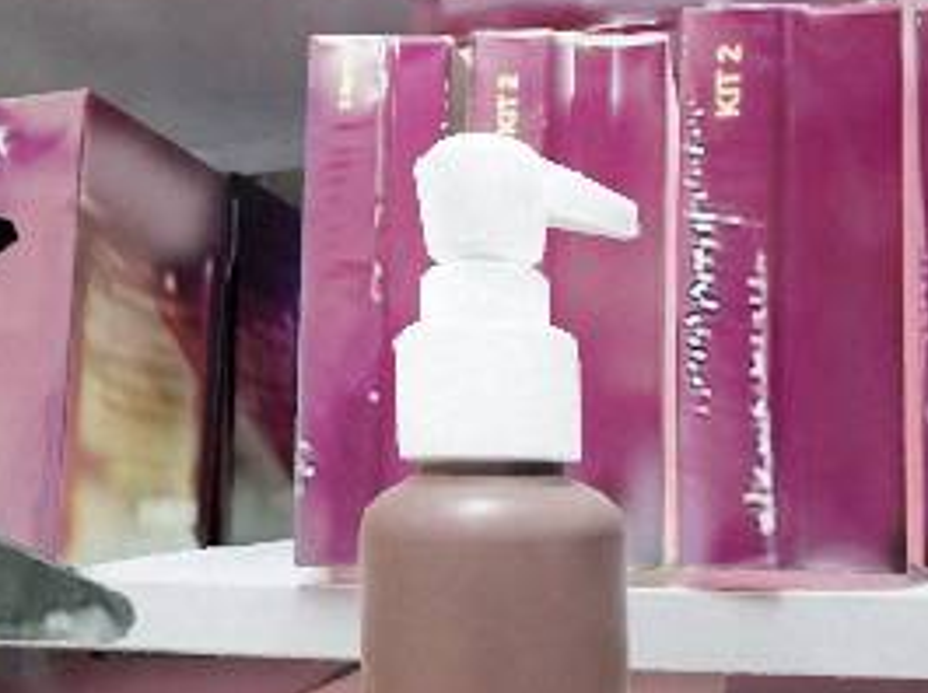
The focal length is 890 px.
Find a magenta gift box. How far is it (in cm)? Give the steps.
Pixel: (807, 162)
Edges: (791, 3), (791, 569)
Span in the image = 569 - 3 = 566 px
Actual span ≈ 20.6 cm
Depth = focal length × actual span / span in the image = 890 × 20.6 / 566 = 32.4 cm
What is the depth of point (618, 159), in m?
0.34
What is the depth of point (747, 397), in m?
0.32
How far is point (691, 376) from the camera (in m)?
0.32
